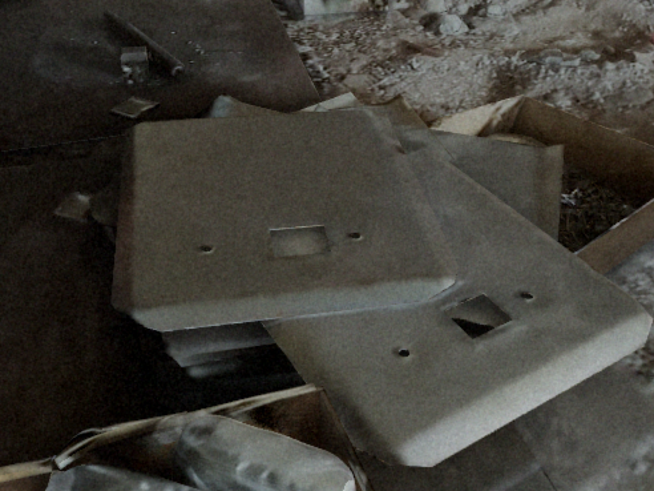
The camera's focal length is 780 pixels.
Query: Depth reading at the cover plate seen at (325, 173)?
Result: 393 millimetres
Query: is the camera less than 400 millimetres away from pixel (527, 331)
Yes or no?
Result: Yes
Query: Say which is nearer to the lens: pixel (504, 331) or pixel (632, 198).
Result: Pixel (504, 331)
